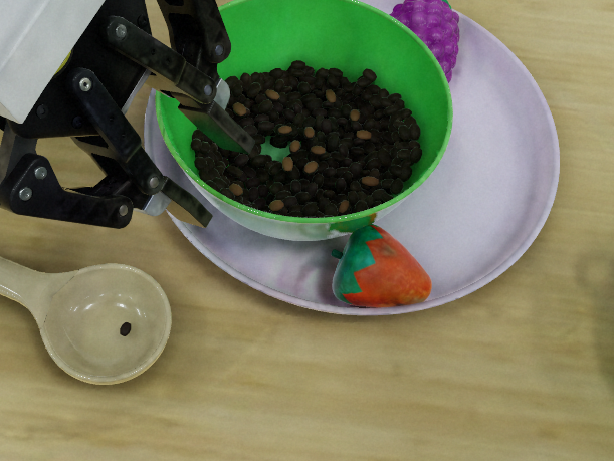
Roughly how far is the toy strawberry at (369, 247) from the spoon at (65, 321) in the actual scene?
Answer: 163 mm
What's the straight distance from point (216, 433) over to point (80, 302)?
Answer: 100 mm
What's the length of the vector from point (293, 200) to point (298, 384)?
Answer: 102 mm
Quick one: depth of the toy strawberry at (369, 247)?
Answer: 437 mm
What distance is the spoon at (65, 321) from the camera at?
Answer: 445 mm
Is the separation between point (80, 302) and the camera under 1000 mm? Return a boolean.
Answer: True
